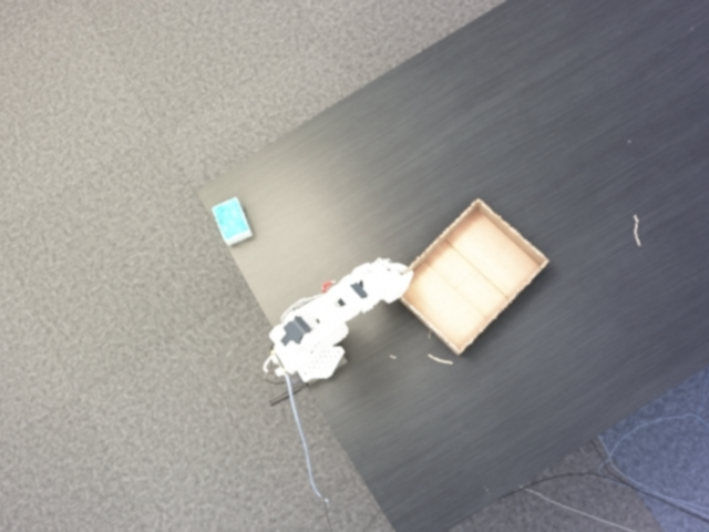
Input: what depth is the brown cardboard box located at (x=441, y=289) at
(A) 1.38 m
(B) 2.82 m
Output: A
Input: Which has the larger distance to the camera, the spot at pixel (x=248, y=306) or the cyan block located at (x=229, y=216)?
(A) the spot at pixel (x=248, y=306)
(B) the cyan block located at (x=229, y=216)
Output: A
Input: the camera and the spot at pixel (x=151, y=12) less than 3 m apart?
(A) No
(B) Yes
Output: B
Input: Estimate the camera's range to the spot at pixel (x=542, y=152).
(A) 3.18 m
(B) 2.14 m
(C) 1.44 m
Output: C
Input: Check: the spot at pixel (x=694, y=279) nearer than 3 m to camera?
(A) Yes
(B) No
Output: A
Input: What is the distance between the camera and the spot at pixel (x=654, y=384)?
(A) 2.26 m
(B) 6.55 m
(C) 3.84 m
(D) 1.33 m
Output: D
